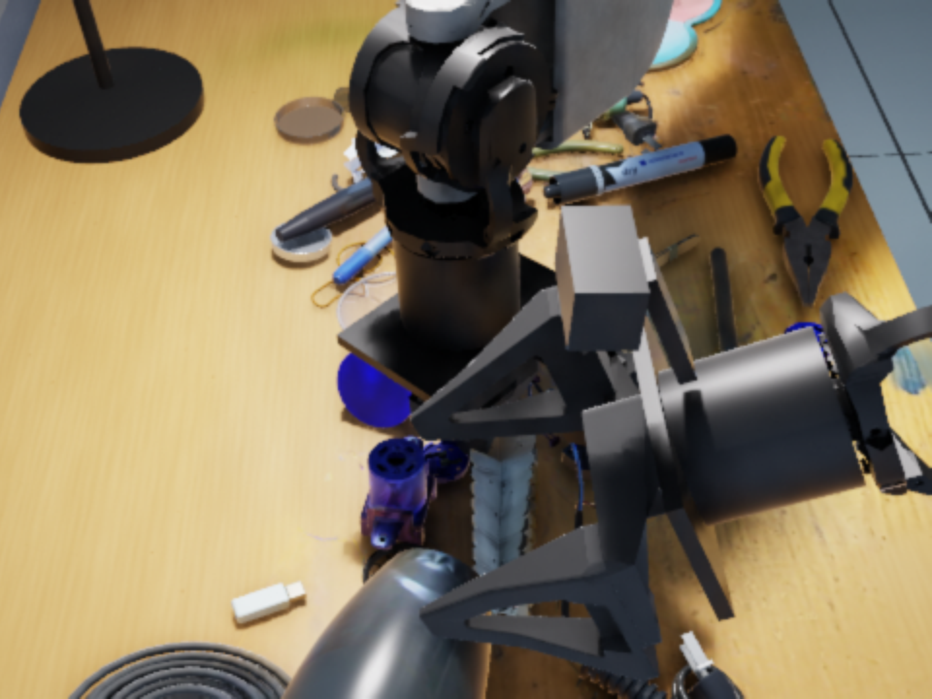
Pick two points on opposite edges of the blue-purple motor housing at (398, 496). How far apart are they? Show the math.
Real size ≈ 5.5 cm
Opposite edges: (392, 545), (407, 436)
Size in pixels = √((407 − 392)² + (545 − 436)²) = 110 px
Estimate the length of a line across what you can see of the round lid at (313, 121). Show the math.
Real size ≈ 5.1 cm
Opposite edges: (274, 121), (343, 121)
Size in pixels = 343 − 274 = 69 px
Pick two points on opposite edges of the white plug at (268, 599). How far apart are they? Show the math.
Real size ≈ 3.6 cm
Opposite edges: (235, 611), (304, 588)
Size in pixels = √((304 − 235)² + (611 − 588)²) = 73 px
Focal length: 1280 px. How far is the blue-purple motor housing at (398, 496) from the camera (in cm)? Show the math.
Depth = focal length × real size ÷ size in pixels = 1280 × 5.5 ÷ 110 = 64.0 cm
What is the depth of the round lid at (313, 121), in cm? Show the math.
Depth = focal length × real size ÷ size in pixels = 1280 × 5.1 ÷ 69 = 94.6 cm
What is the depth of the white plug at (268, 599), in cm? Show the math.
Depth = focal length × real size ÷ size in pixels = 1280 × 3.6 ÷ 73 = 63.1 cm
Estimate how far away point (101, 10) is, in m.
1.092
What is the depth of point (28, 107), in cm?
96.7
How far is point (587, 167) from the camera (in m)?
0.836
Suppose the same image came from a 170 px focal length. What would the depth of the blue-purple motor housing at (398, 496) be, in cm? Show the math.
Depth = focal length × real size ÷ size in pixels = 170 × 5.5 ÷ 110 = 8.5 cm
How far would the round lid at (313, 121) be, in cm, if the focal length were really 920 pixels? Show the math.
Depth = focal length × real size ÷ size in pixels = 920 × 5.1 ÷ 69 = 68.0 cm
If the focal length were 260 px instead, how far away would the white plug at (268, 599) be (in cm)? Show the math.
Depth = focal length × real size ÷ size in pixels = 260 × 3.6 ÷ 73 = 12.8 cm
